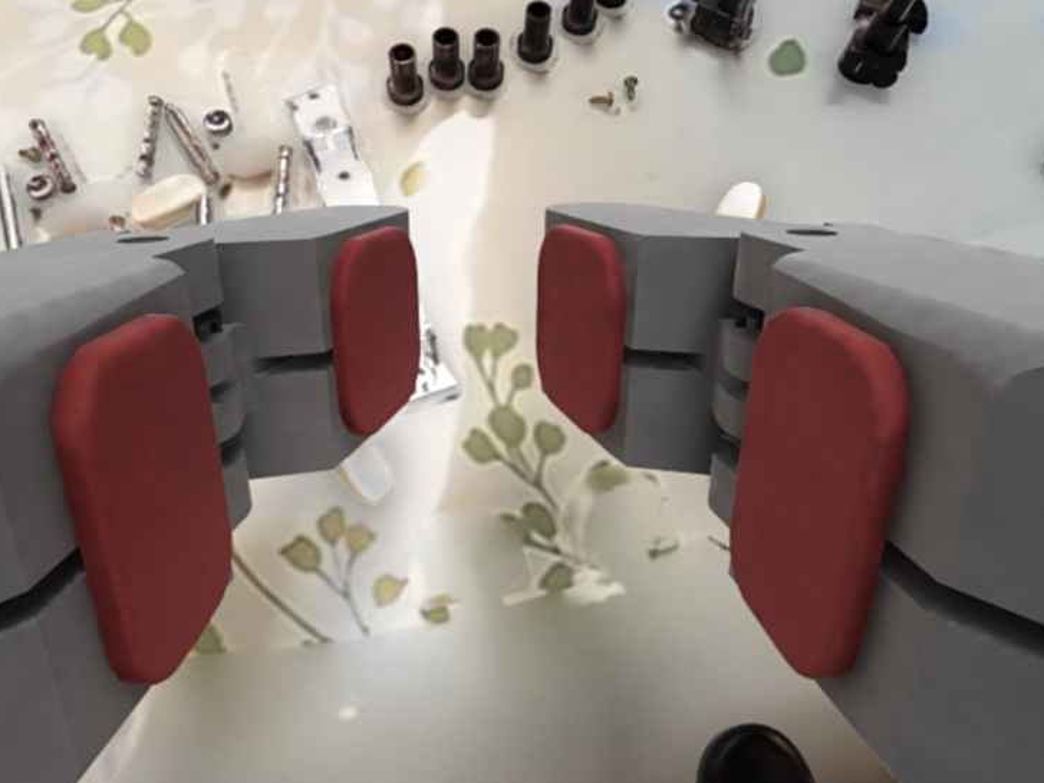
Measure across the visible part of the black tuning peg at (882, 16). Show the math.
Physical size ~ 2.2 cm
Edges: (856, 8), (924, 31)
Apparent size = sqrt((924 - 856)**2 + (31 - 8)**2) = 72 px
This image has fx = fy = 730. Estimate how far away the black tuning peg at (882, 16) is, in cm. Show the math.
Distance from the camera = focal length * physical size / apparent size = 730 * 2.2 / 72 = 22.3 cm
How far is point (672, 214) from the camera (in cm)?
11.8
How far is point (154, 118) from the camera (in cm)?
20.7
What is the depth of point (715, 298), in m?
0.097
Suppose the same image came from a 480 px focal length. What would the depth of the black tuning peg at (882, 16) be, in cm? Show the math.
Distance from the camera = focal length * physical size / apparent size = 480 * 2.2 / 72 = 14.7 cm
